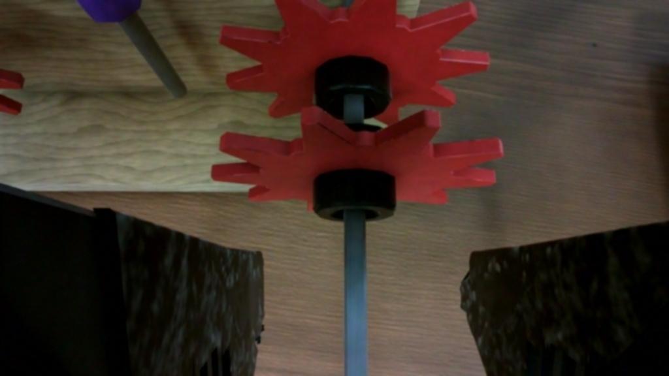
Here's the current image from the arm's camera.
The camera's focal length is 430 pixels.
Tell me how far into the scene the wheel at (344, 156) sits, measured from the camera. 10.6 centimetres
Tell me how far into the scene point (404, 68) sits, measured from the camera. 13.1 centimetres
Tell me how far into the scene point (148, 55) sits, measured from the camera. 14.5 centimetres
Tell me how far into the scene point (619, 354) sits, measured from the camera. 4.5 centimetres
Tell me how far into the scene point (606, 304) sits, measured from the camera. 4.7 centimetres
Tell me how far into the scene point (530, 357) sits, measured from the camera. 6.8 centimetres
